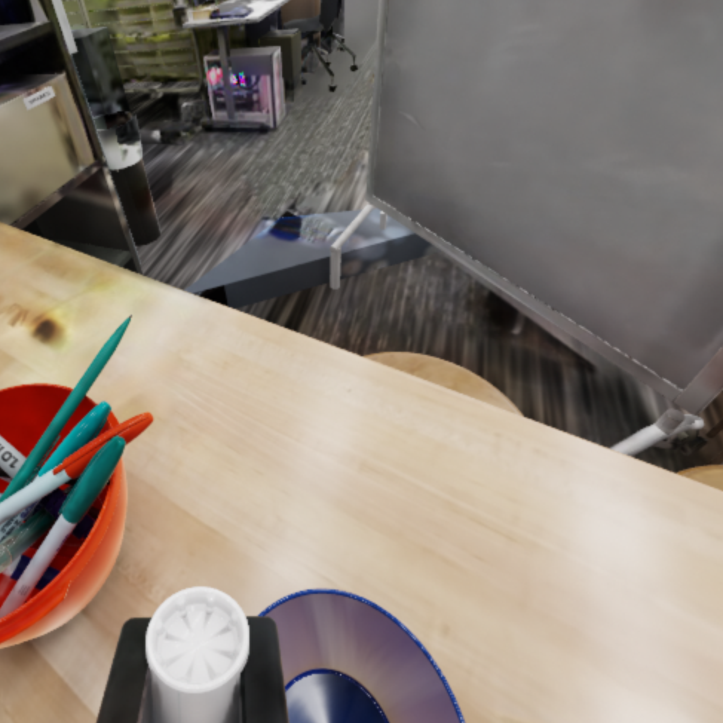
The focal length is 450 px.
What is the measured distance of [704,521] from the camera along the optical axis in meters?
0.35

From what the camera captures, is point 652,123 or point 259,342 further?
point 652,123

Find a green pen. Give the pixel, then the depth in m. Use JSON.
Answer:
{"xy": [63, 419], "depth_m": 0.228}

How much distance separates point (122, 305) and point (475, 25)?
49.94 inches

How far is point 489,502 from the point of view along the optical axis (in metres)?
0.33

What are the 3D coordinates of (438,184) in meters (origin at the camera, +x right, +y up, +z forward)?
(0.196, 0.634, 1.576)

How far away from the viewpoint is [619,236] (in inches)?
49.37

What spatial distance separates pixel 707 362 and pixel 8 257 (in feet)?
4.63

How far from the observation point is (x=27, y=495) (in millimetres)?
203

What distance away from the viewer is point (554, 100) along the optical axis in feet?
3.84

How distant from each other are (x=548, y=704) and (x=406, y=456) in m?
0.13

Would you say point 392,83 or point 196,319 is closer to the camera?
point 196,319

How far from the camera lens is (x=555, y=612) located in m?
0.30

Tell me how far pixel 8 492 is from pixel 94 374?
0.08 meters

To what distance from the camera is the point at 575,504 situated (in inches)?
13.49

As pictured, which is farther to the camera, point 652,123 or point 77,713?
point 652,123

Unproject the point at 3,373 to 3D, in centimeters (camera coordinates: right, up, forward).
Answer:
(-33.3, -1.0, 33.1)

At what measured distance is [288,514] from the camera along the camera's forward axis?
305 millimetres
